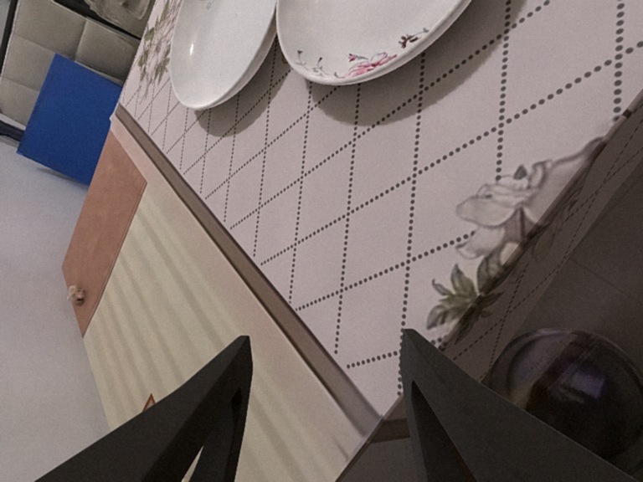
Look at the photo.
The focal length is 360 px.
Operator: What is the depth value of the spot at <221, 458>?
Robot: Somewhere near 8.9 cm.
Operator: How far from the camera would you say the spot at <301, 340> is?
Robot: The camera is 31.8 cm from the spot at <301, 340>.
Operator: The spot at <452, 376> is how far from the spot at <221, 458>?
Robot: Just about 5.9 cm.
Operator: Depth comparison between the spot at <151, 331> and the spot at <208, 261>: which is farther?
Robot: The spot at <151, 331> is the more distant one.
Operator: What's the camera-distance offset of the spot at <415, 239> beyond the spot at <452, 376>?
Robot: It's 18.6 cm farther away.
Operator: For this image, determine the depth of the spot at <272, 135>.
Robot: The camera is 37.7 cm from the spot at <272, 135>.
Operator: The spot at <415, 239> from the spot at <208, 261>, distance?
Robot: About 26.1 cm, straight-line.
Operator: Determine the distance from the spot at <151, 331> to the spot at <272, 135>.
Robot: Best guess: 31.8 cm.
